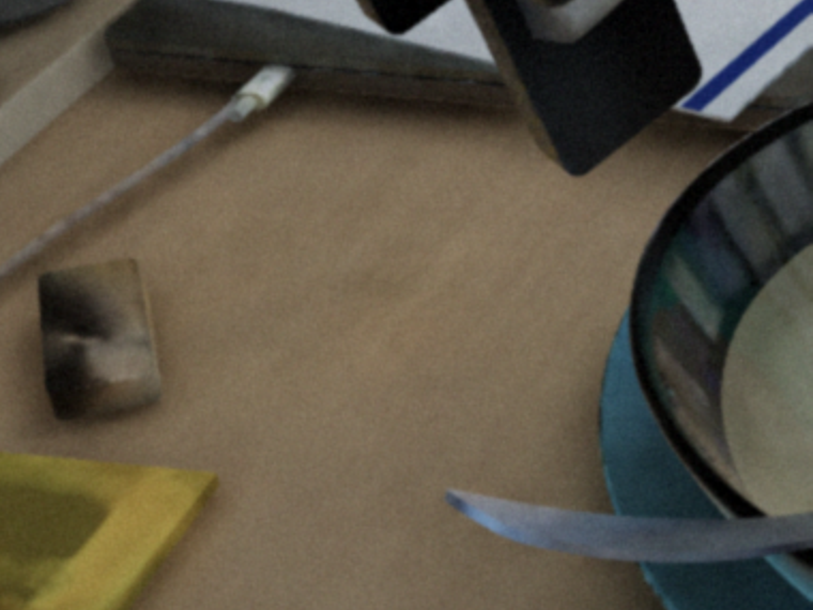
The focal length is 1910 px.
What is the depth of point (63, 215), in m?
0.601
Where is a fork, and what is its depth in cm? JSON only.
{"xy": [679, 546], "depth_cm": 27.8}
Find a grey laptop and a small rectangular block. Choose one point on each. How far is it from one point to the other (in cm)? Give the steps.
Grey laptop: pixel (334, 63), depth: about 61.8 cm
Small rectangular block: pixel (90, 379), depth: about 49.9 cm
Offset in the image plane: about 10.8 cm
Depth offset = 61.8 - 49.9 = 11.9 cm
Straight-line distance = sqrt(offset in the image plane^2 + depth offset^2) = sqrt(10.8^2 + 11.9^2) = 16.1 cm
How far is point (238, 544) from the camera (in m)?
0.446
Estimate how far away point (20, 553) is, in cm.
45.3
